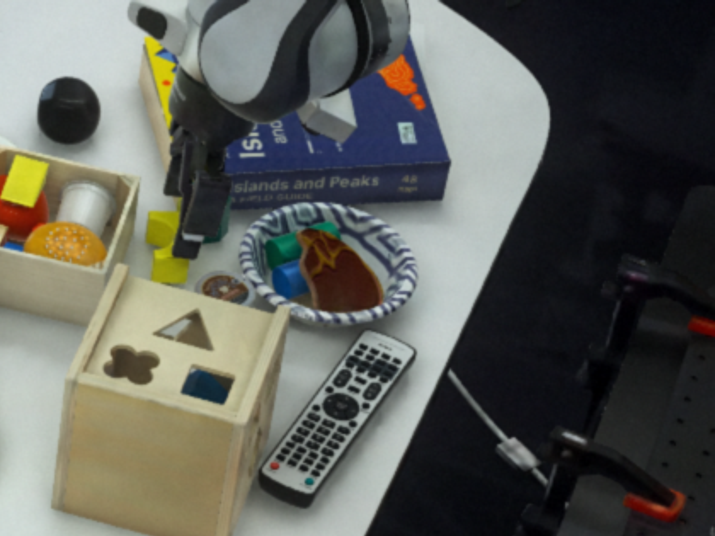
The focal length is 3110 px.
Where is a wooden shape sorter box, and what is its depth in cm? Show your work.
Location: (165, 461)
Edges: (134, 532), (196, 293)
Size in pixels = sqrt((196 - 134)^2 + (532 - 293)^2) = 247 px
Physical size ≈ 19.0 cm
Depth = focal length * physical size / size in pixels = 3110 * 19.0 / 247 = 239.2 cm
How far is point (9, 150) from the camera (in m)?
2.62
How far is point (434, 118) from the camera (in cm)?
273.2
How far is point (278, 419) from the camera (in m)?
2.50
